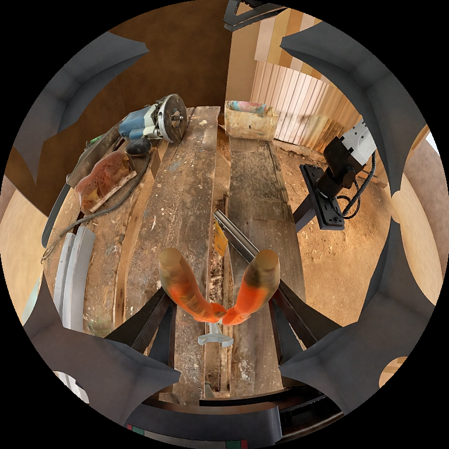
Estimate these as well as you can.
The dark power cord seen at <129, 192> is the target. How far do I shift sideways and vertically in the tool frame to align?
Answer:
21.4 cm left, then 1.4 cm down
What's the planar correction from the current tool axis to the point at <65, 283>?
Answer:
32.2 cm left, then 11.1 cm down
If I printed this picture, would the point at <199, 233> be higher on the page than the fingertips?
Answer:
yes
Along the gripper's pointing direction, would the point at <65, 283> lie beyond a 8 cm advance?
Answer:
no
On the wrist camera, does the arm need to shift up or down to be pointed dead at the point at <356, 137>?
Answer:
up
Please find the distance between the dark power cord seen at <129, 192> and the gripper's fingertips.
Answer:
33.7 cm
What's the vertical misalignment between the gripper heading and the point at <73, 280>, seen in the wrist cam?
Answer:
9.8 cm down
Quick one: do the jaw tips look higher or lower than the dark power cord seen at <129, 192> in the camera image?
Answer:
lower
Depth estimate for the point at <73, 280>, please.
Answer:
18.2 cm
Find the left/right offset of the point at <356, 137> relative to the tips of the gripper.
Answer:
25.9 cm right
